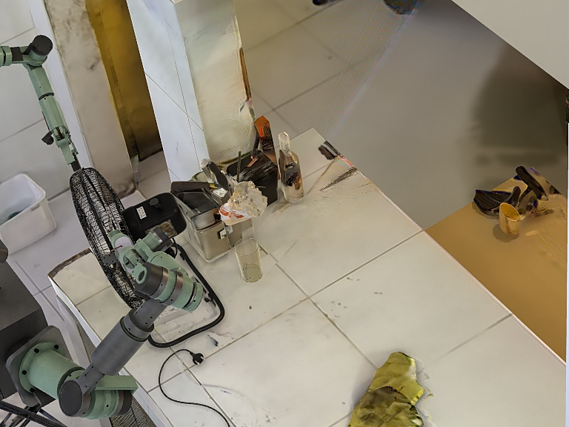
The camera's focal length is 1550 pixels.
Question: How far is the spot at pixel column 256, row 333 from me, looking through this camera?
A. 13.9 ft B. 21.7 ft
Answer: A

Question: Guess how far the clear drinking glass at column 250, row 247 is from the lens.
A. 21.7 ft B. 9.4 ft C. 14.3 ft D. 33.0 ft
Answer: C

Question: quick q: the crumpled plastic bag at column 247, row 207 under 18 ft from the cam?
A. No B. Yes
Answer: B

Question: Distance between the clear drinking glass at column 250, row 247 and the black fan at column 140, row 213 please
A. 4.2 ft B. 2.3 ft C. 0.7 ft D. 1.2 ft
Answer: D

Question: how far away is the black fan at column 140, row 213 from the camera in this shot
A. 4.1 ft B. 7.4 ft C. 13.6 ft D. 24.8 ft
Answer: C

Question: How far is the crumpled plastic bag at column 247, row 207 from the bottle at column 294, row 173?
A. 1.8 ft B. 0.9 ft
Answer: B

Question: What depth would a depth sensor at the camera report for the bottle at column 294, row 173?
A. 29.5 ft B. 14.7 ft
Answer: B

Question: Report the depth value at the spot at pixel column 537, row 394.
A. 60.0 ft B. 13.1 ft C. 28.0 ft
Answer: B

